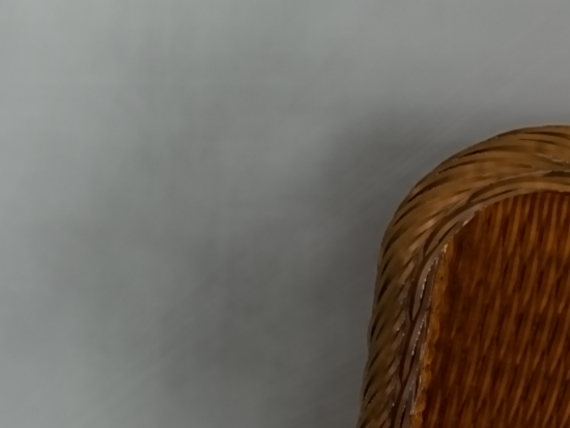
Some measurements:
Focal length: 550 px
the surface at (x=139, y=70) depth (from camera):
23.3 cm
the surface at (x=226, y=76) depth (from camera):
22.4 cm
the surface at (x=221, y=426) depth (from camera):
28.1 cm
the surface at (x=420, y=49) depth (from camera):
20.4 cm
